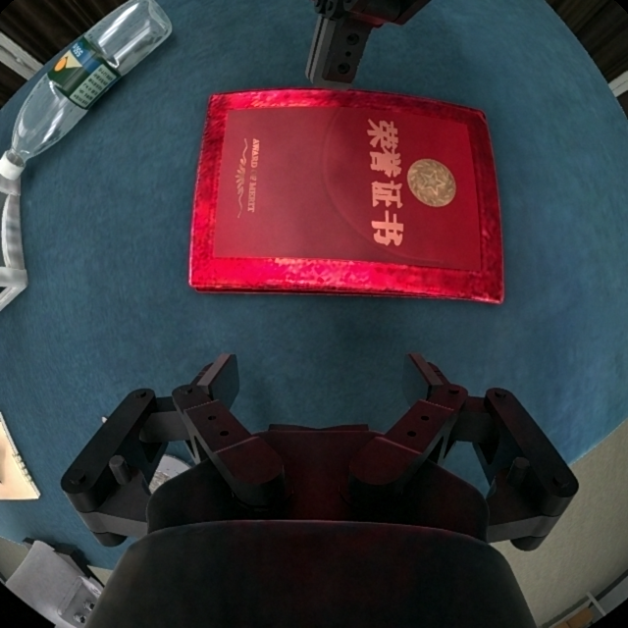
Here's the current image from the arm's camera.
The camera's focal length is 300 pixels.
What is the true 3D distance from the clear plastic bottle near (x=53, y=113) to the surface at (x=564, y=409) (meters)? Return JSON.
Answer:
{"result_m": 0.538}
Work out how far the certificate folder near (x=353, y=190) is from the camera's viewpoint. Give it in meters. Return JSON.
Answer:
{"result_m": 0.181}
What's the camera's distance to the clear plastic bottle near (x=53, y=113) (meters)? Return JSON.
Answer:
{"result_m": 0.151}
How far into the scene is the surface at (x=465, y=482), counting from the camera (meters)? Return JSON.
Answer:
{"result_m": 0.060}
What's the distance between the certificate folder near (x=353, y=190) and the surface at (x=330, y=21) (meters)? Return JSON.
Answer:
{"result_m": 0.108}
